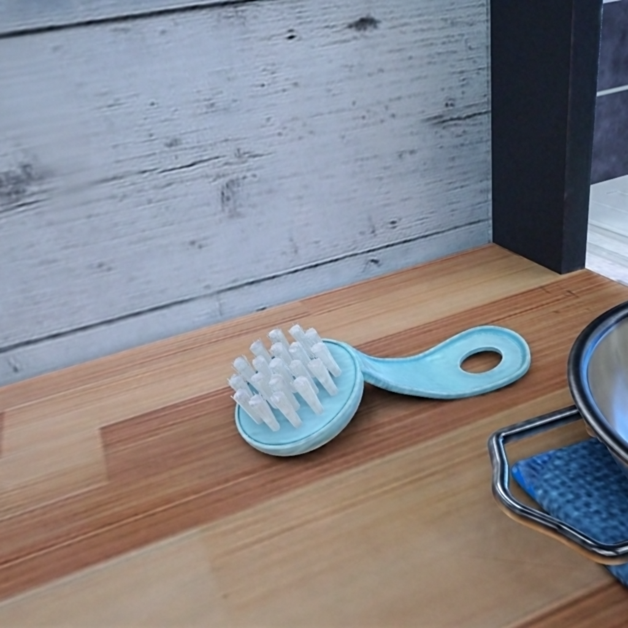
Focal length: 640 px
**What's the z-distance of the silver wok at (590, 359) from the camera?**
Approximately 148 millimeters.

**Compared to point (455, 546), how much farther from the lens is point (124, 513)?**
About 25 millimeters further away.

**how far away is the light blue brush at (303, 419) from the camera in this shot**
Depth: 180 millimeters.

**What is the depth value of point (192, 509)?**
It's roughly 172 millimeters from the lens.

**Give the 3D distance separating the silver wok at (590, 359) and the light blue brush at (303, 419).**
The distance is about 77 millimeters.

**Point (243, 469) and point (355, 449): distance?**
~33 millimeters

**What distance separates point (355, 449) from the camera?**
Point (355, 449) sits about 185 millimeters away.

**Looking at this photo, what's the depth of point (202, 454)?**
Close to 192 millimeters.

